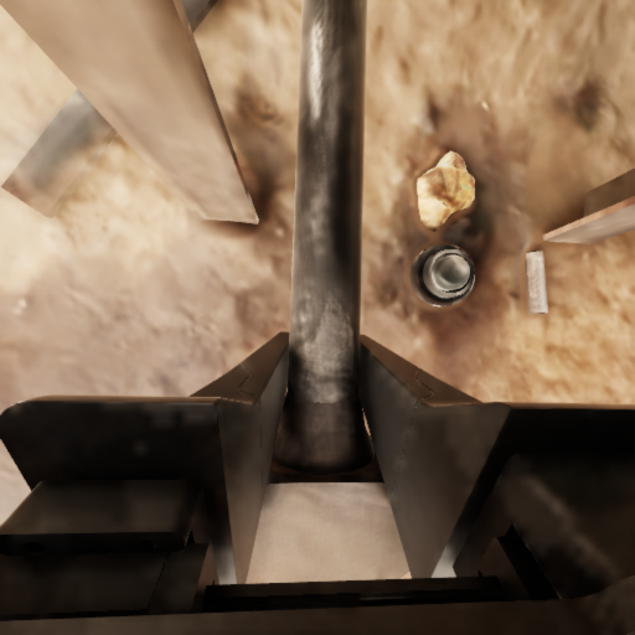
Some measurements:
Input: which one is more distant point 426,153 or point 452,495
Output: Point 426,153
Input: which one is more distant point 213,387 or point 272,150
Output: Point 272,150
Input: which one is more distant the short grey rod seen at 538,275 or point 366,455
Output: The short grey rod seen at 538,275
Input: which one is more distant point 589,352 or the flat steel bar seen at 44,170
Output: Point 589,352
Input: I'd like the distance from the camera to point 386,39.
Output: About 190 mm
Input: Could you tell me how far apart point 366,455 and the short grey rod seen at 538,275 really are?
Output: About 180 mm
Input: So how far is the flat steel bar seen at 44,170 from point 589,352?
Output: About 392 mm
